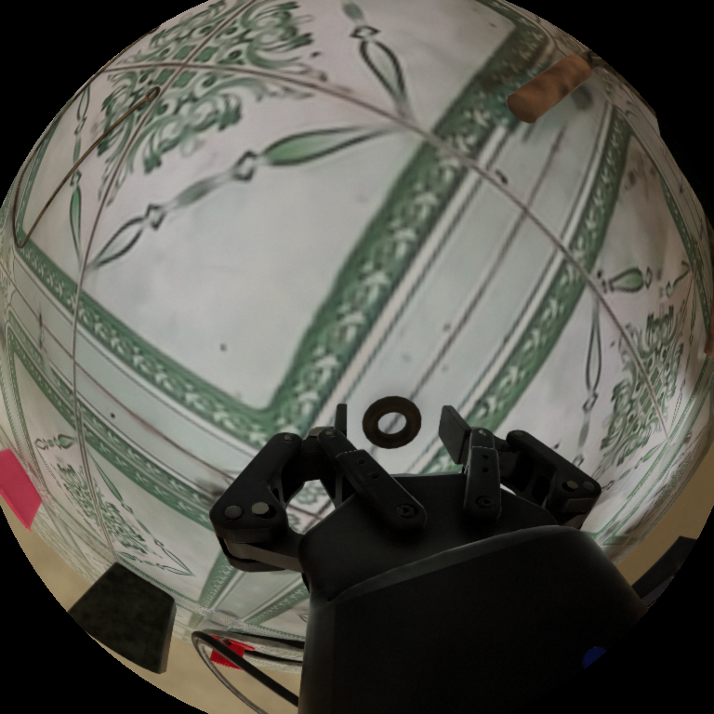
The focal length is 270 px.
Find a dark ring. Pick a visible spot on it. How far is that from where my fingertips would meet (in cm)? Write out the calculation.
Where the fingertips would meet: pixel (394, 415), depth ≈ 16.7 cm
Dark ring: pixel (408, 435), depth ≈ 17.1 cm
Ahead = object depth - fingertip depth = 17.1 - 16.7 = 0.4 cm
Right of the fingertips ≈ 1.1 cm
Down from the fingertips ≈ 1.5 cm
Distance = sqrt(ahead^2 + right^2 + down^2) = sqrt(0.4^2 + 1.1^2 + 1.5^2) = 1.9 cm
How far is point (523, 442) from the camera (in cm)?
10.3
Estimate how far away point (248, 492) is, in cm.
7.3
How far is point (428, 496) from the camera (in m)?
0.08
